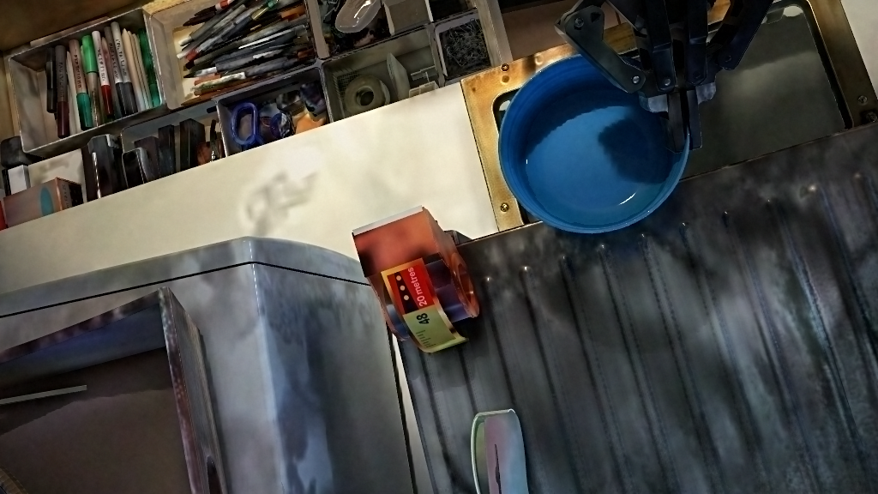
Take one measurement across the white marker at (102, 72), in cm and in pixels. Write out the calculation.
True span ≈ 12.9 cm
Opposite edges: (95, 30), (110, 116)
Span in pixels = √((110 - 95)² + (116 - 30)²) = 87 px
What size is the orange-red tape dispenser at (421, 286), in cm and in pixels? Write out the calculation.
True span ≈ 10.1 cm
Opposite edges: (395, 214), (444, 348)
Span in pixels = √((444 - 395)² + (348 - 214)²) = 143 px
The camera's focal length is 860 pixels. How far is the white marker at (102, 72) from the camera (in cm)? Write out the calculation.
Distance from the camera = focal length · true span / span in pixels = 860 · 12.9 / 87 = 127.5 cm
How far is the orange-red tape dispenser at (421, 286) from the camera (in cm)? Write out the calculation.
Distance from the camera = focal length · true span / span in pixels = 860 · 10.1 / 143 = 60.7 cm
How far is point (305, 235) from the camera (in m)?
0.934
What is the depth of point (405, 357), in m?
0.631
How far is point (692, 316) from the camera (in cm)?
58.0
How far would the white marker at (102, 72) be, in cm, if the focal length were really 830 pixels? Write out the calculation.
Distance from the camera = focal length · true span / span in pixels = 830 · 12.9 / 87 = 123.1 cm
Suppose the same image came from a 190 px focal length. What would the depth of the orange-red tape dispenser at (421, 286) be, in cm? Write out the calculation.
Distance from the camera = focal length · true span / span in pixels = 190 · 10.1 / 143 = 13.4 cm
